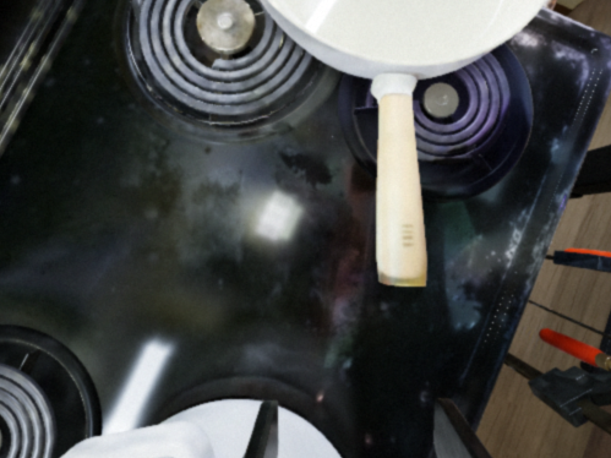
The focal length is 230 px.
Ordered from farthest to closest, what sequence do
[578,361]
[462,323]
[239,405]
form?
[578,361] → [462,323] → [239,405]

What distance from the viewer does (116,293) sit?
248mm

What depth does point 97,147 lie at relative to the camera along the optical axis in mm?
248

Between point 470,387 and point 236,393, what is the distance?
0.740 feet

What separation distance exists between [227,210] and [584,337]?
5.714 ft

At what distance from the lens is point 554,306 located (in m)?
1.08

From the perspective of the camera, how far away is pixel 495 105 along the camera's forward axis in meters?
0.21

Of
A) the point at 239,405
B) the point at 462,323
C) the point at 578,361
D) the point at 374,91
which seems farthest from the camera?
the point at 578,361

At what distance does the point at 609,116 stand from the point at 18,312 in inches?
82.56

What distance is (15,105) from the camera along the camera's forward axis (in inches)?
9.81

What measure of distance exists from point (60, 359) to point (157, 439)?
197 mm

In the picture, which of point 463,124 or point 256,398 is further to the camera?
point 256,398

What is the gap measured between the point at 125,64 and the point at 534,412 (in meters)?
1.84

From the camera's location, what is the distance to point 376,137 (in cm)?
25.3

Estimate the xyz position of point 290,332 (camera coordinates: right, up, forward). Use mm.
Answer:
(-12, -100, 238)

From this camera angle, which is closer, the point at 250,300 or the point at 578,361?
the point at 250,300

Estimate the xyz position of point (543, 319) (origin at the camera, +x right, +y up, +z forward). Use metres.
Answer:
(1.156, -0.430, 1.084)

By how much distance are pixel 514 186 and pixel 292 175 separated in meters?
0.23

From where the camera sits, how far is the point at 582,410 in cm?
24.5

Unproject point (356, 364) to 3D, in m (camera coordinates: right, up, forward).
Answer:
(0.052, -0.130, 0.234)

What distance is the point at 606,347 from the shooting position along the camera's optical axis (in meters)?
0.98

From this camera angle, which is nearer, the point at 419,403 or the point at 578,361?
the point at 419,403

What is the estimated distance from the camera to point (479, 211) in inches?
8.89
